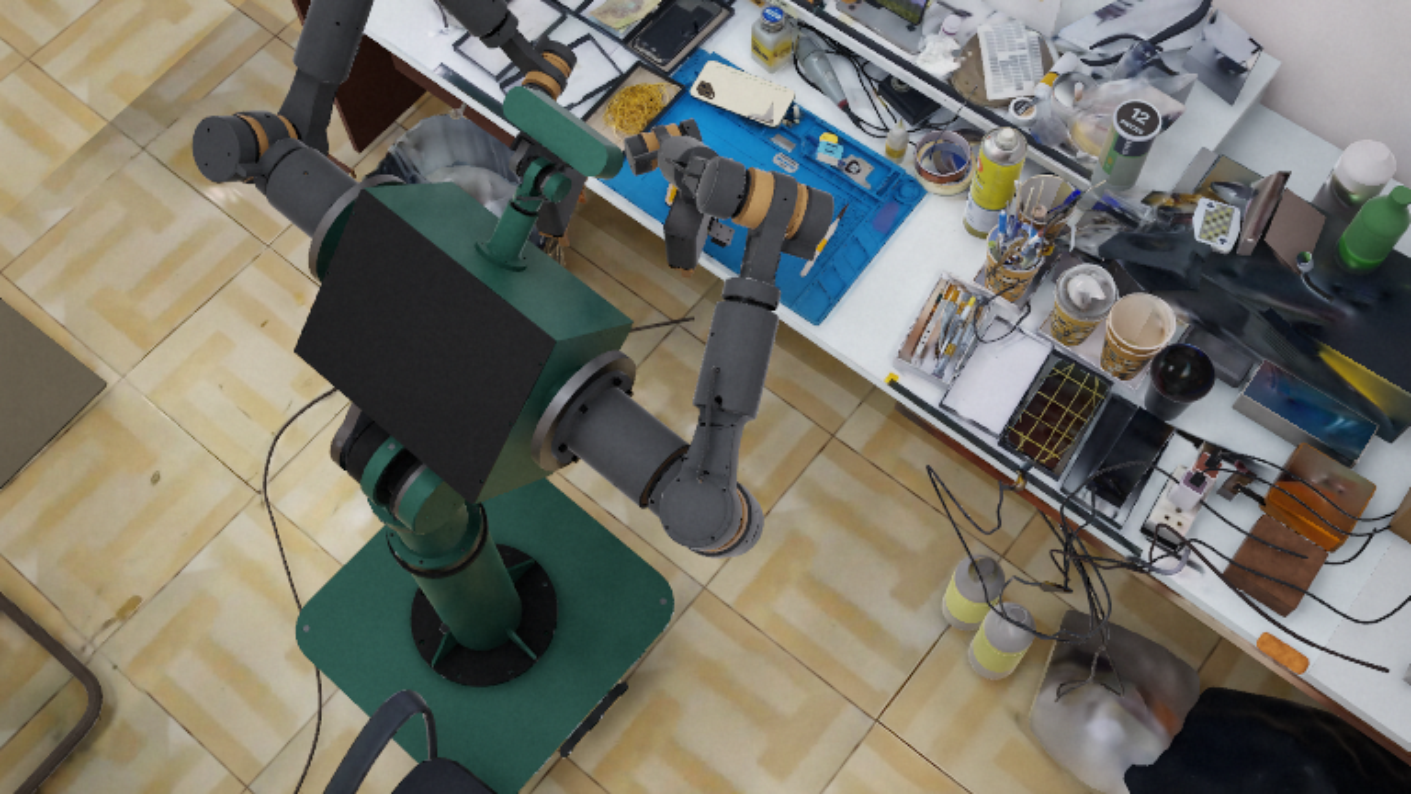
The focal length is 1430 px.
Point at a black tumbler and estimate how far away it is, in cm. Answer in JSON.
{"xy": [1185, 362], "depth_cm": 195.6}
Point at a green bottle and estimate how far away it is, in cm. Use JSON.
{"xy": [1358, 250], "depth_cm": 194.6}
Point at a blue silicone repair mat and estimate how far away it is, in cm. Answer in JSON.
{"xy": [829, 271], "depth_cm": 216.5}
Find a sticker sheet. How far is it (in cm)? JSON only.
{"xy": [1002, 79], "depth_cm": 217.4}
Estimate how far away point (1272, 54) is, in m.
2.192
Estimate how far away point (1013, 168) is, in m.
2.015
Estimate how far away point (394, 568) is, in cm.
248.8
